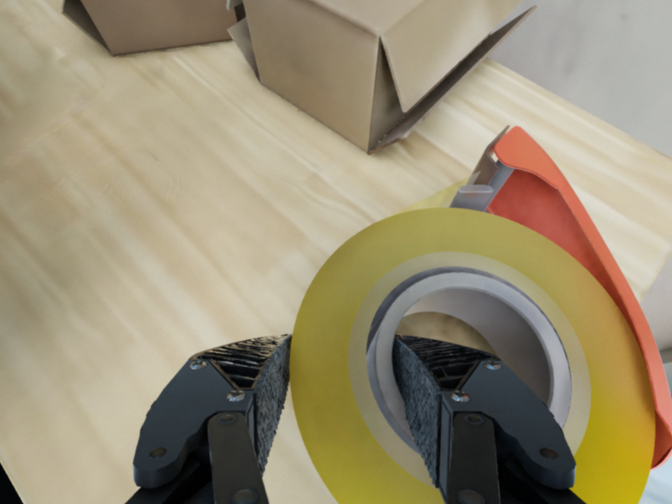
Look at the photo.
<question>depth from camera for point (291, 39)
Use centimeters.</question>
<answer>It's about 25.0 cm away.</answer>
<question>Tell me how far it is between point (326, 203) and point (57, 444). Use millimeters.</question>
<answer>It's about 209 mm.</answer>
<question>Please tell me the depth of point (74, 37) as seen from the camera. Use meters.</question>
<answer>It's about 0.348 m away.</answer>
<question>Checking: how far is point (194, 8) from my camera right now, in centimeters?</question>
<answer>31.1 cm, roughly.</answer>
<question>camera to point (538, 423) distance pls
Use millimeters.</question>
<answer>I'd estimate 85 mm.</answer>
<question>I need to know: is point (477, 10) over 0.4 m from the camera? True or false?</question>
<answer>False.</answer>
